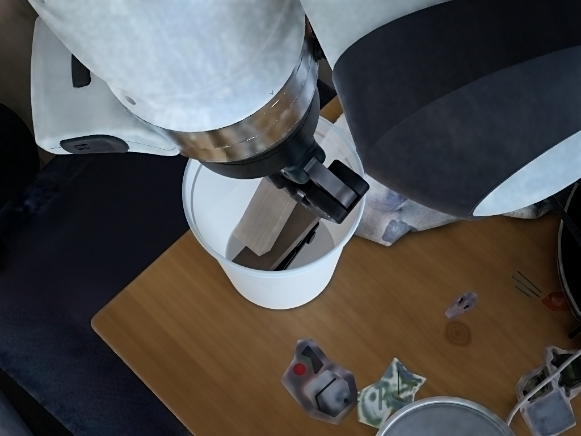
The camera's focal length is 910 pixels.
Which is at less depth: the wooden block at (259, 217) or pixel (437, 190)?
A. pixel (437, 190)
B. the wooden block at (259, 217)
A
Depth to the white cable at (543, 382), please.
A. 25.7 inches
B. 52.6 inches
A
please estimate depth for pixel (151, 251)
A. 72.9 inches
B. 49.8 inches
B
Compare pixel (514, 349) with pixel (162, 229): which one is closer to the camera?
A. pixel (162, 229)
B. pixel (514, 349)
B
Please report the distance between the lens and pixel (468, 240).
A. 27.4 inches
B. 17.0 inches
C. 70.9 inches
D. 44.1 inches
A
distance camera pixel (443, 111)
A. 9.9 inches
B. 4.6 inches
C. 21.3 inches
A
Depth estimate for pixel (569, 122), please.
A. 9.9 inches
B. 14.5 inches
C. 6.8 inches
A
